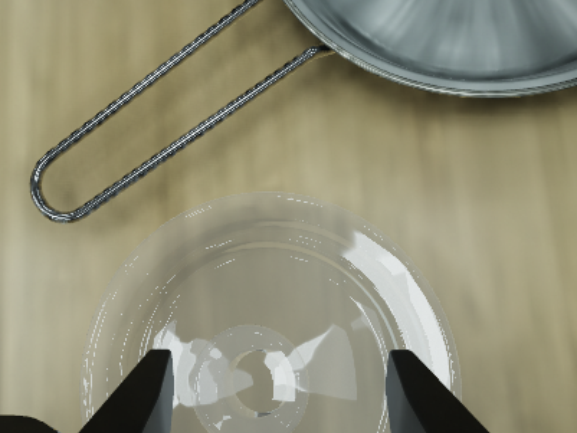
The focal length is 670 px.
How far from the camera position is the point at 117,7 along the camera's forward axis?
0.647 feet

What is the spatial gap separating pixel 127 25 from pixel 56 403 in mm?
110

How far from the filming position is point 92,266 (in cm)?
18.5

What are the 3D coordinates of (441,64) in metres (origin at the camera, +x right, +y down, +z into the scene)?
(0.040, -0.041, 0.177)

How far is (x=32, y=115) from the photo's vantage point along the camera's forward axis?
0.196m

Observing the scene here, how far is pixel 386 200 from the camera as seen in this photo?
175 mm

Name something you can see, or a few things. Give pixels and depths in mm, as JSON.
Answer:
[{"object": "silver pan", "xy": [448, 33], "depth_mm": 178}]

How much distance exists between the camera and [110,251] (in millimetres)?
185

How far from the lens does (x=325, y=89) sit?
183mm

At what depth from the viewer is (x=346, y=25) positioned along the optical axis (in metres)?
0.183

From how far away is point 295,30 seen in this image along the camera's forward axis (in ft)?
0.613

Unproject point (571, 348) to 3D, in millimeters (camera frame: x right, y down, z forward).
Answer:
(67, 31, 163)

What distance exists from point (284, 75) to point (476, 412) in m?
0.094

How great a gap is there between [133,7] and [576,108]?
127 mm

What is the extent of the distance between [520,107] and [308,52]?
57mm

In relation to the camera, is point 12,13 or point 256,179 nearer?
point 256,179

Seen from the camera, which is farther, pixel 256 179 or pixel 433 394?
pixel 256 179

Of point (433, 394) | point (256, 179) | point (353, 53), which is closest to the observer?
point (433, 394)
